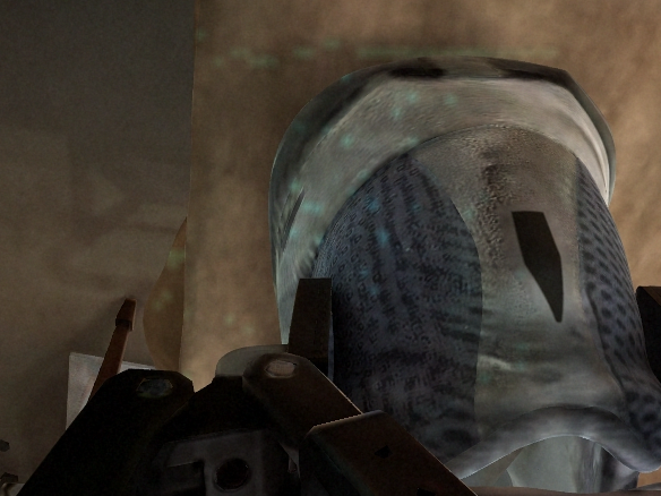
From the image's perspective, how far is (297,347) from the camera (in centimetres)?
13.2

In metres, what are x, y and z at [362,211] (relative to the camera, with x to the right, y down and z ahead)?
(0.007, -0.008, 0.159)

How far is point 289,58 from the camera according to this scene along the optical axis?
222 mm

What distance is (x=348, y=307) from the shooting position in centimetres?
15.2

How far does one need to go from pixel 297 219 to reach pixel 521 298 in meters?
0.07

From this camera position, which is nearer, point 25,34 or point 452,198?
point 452,198

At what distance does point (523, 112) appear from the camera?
163 millimetres

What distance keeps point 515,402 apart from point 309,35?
13.2cm

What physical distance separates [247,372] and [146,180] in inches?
44.64

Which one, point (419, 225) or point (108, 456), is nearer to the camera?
point (108, 456)

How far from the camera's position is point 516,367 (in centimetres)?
12.5

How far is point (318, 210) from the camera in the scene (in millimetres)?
175

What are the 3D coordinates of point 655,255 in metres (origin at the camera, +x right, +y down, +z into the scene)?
(0.114, 0.003, 0.268)

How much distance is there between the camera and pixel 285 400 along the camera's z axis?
110 mm

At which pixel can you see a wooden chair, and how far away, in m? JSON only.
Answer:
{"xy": [116, 359], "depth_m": 1.256}

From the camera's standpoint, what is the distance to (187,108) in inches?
44.22

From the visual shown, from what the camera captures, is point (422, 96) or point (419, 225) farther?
point (422, 96)

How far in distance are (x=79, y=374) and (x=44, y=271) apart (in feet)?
0.87
